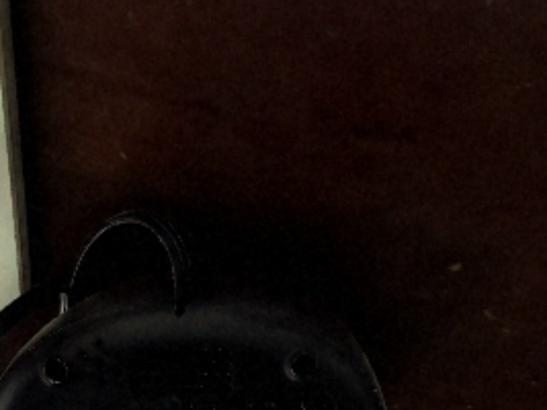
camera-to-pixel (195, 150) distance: 139 mm
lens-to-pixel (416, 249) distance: 147 mm
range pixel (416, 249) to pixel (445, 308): 22 mm
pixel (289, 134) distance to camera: 136 mm
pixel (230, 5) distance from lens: 125 mm
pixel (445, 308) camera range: 155 mm
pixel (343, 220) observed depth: 145 mm
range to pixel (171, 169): 142 mm
